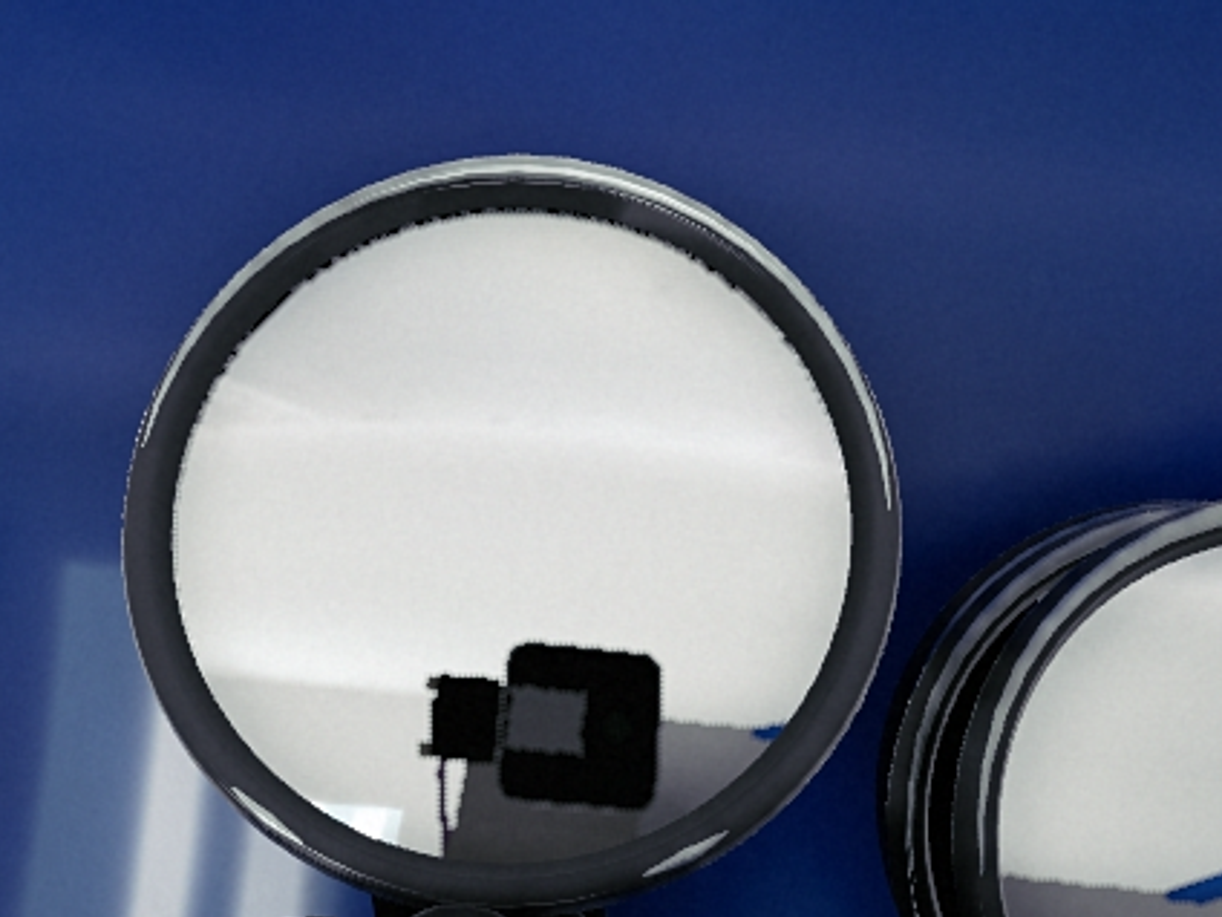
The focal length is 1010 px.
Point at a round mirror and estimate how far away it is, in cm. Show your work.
Pixel: (433, 586)
Edges: (239, 813), (786, 265)
Size in the image = √((786 − 239)² + (813 − 265)²) = 774 px
Actual size ≈ 7.9 cm
Distance = focal length × actual size / size in the image = 1010 × 7.9 / 774 = 10.3 cm
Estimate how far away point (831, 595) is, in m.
0.103
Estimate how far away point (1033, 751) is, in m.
0.107
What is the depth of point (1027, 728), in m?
0.108
